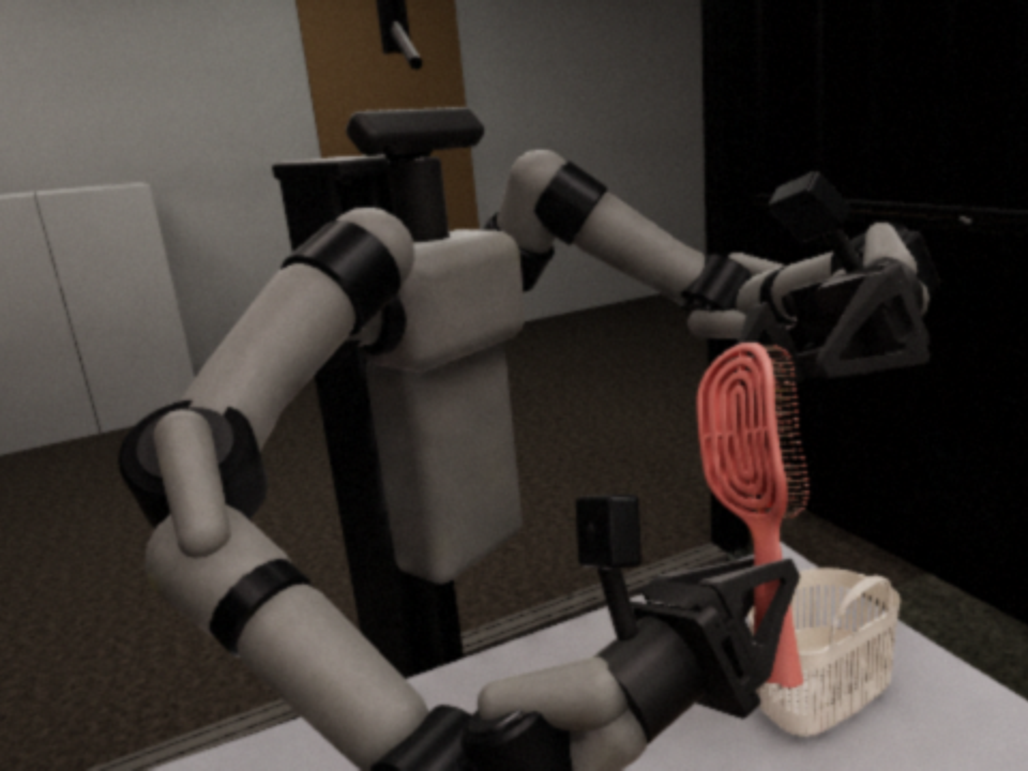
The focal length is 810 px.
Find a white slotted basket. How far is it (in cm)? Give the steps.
Pixel: (834, 656)
Opposite edges: (805, 736), (863, 576)
Size in pixels = sqrt((863 - 805)^2 + (736 - 576)^2) = 170 px
Actual size: about 16.7 cm
Depth = focal length * actual size / size in pixels = 810 * 16.7 / 170 = 79.6 cm
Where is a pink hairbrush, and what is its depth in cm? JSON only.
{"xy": [737, 435], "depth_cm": 53.5}
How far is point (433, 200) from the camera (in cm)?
90.3
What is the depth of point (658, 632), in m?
0.47
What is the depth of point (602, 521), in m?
0.46
